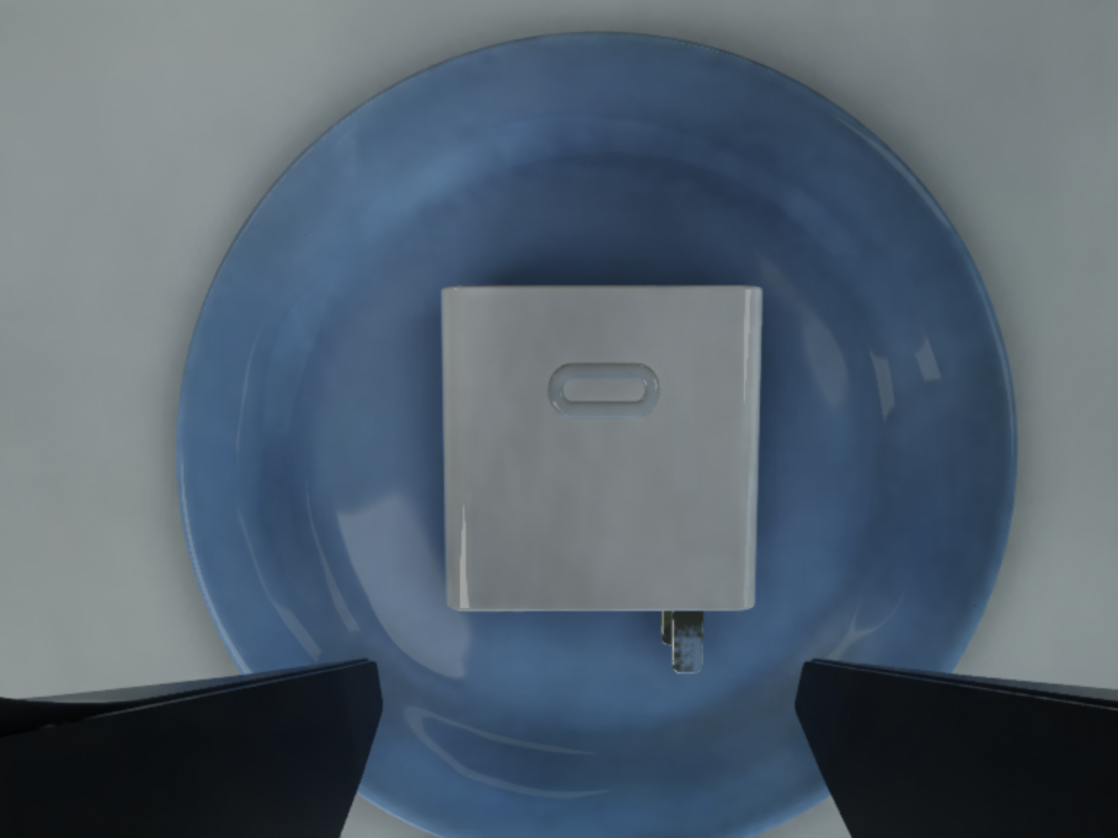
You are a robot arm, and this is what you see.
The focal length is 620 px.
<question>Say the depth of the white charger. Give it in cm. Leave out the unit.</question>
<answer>11.2</answer>
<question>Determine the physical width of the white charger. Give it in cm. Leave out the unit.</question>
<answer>5.7</answer>
